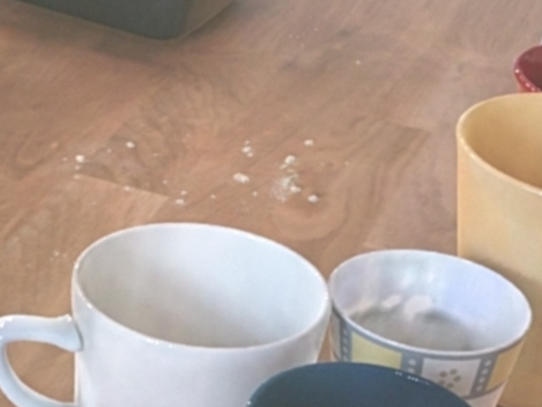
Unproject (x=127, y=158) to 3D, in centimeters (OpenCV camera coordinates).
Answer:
(-7.5, -2.3, 120.0)

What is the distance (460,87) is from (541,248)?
1.233 feet

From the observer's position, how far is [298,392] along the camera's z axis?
2.797ft

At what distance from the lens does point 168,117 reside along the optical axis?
125.2cm

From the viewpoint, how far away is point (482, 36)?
141.2 cm

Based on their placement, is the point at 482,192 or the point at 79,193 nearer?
the point at 482,192

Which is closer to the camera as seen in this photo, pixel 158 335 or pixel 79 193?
pixel 158 335

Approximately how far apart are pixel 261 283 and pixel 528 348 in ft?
0.412

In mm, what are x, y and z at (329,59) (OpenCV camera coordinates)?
(35, -85, 1350)

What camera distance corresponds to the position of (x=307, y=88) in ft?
4.295

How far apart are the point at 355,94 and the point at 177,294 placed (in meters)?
0.363

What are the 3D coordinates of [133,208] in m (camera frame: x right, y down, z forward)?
(-0.069, 0.003, 1.151)

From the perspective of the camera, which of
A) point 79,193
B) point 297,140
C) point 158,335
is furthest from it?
point 297,140

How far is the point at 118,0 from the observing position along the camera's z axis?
1.331 metres

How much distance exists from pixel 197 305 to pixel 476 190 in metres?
0.130

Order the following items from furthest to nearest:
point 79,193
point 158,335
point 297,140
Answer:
point 297,140 > point 79,193 > point 158,335

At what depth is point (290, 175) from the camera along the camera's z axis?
1206 mm

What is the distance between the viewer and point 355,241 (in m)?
1.149

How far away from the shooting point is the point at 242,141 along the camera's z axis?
4.054 ft

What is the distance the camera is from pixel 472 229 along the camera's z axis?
39.26 inches

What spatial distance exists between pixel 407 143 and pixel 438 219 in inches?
3.45

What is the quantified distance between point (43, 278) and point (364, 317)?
0.588 feet
